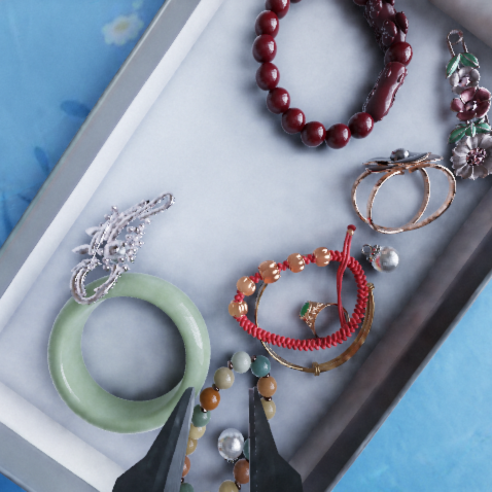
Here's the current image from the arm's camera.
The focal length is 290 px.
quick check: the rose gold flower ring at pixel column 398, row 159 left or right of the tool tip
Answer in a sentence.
From the hand's current position, the rose gold flower ring at pixel column 398, row 159 is to the right.

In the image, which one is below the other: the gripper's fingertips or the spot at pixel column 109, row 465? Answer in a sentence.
The spot at pixel column 109, row 465 appears below the gripper's fingertips in the image.

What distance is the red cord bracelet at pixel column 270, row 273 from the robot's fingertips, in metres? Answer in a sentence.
Distance from the claw tips to the red cord bracelet at pixel column 270, row 273 is estimated at 0.052m.

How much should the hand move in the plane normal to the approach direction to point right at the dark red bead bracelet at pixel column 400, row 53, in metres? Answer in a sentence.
The sideways and vertical offset from the gripper's axis to the dark red bead bracelet at pixel column 400, row 53 is 0.081m right and 0.125m up.

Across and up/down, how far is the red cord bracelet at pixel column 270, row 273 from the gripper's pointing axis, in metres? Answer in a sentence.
To center the red cord bracelet at pixel column 270, row 273 on the tool axis, the gripper moves 0.020m right and 0.029m up.

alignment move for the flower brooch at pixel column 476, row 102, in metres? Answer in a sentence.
Getting the TCP in line with the flower brooch at pixel column 476, row 102 takes 0.121m right and 0.104m up.

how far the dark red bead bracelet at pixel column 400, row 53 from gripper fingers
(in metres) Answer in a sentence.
The Euclidean distance from the gripper fingertips to the dark red bead bracelet at pixel column 400, row 53 is 0.167m.

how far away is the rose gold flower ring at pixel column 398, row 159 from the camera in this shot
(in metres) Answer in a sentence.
From where the picture was taken, the rose gold flower ring at pixel column 398, row 159 is about 0.129m away.

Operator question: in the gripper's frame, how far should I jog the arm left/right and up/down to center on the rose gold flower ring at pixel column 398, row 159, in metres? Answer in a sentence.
Aligning the claw with the rose gold flower ring at pixel column 398, row 159 in the gripper's frame takes 0.078m right and 0.079m up.

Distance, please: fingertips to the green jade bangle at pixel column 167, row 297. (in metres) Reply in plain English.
Straight-line range from the fingertips to the green jade bangle at pixel column 167, row 297: 0.051m.

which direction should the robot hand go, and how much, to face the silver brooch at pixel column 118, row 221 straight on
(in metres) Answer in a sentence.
In its own frame, the gripper should go toward the silver brooch at pixel column 118, row 221 by 0.056m left and 0.048m up.

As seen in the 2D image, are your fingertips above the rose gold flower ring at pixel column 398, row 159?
No.

